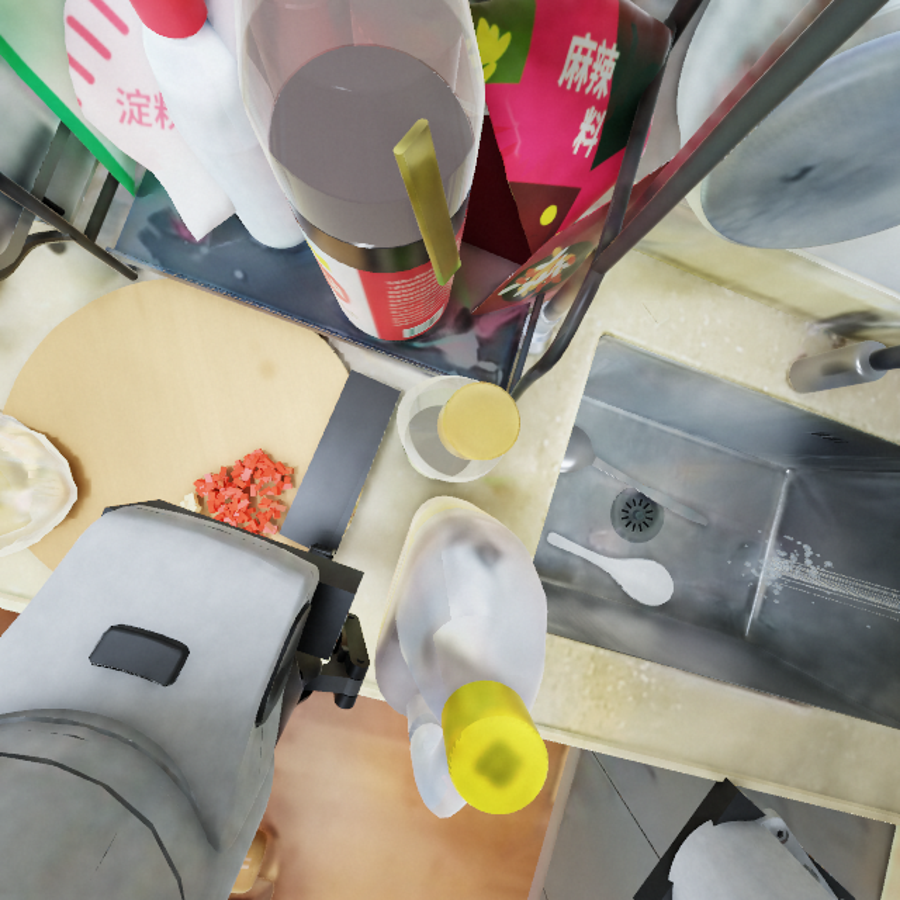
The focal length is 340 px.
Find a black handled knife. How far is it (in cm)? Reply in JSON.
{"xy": [364, 412], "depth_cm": 34.5}
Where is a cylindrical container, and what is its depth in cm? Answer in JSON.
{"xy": [391, 184], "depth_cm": 14.0}
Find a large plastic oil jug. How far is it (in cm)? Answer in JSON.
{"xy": [440, 577], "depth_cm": 17.1}
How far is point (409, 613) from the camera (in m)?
0.175
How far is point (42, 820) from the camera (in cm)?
6.3
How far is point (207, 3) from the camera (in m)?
0.174
